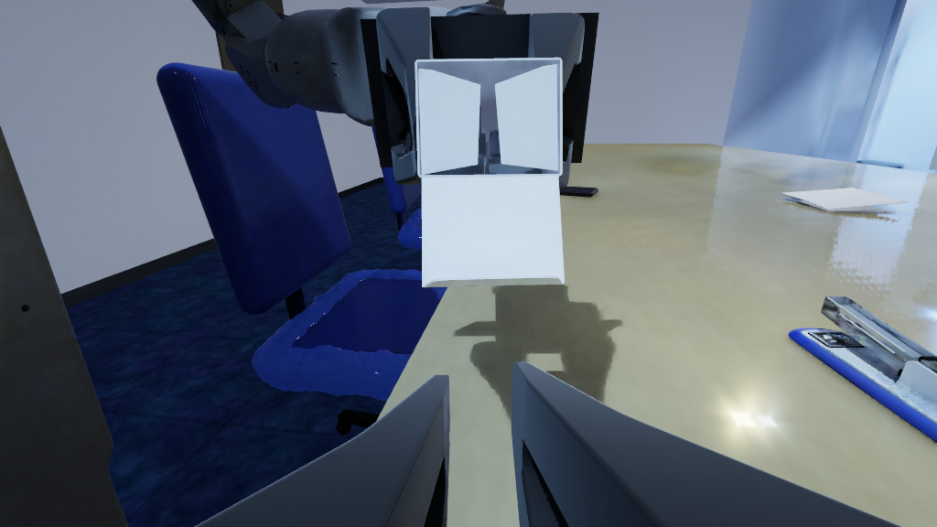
side shift to align with the white box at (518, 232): right: 8 mm
side shift to align with point (481, 306): right: 9 mm
side shift to align with point (924, 338): right: 324 mm
side shift to align with point (72, 501): left: 268 mm
the white box up/down from approach axis (gripper frame): up: 29 mm
Wrist image vertical direction from the gripper axis for point (72, 501): down
